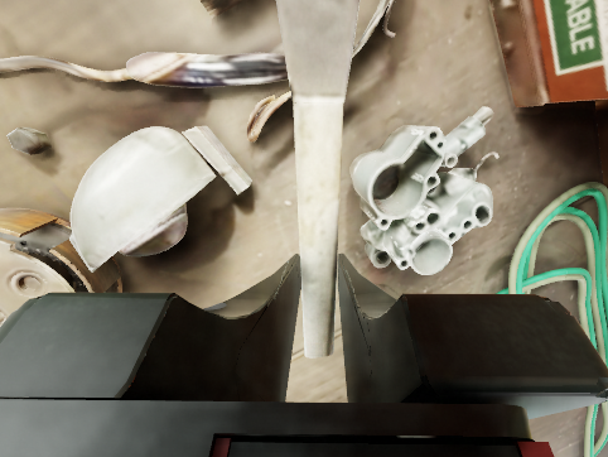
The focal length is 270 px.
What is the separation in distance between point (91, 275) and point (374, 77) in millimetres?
238

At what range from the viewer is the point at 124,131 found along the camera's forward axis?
0.192 meters

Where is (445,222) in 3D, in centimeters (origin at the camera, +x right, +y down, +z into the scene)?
(9.2, -0.4, 16.3)

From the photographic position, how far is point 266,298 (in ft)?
0.277

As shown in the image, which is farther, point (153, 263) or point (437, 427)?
point (153, 263)

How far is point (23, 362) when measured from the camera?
0.032 meters

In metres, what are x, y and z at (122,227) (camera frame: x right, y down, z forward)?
(-0.091, -0.001, 0.148)

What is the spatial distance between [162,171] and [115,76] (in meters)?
0.077

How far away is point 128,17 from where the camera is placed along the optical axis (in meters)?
0.168

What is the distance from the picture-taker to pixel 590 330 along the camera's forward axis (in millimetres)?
289

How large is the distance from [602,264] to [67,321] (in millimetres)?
407

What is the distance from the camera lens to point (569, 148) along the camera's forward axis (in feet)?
0.695

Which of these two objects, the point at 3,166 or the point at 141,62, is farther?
the point at 3,166

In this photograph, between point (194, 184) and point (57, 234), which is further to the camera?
point (57, 234)

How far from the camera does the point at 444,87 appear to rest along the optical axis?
18.9 centimetres

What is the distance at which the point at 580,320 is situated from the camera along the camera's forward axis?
285 millimetres

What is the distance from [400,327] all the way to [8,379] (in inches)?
1.64
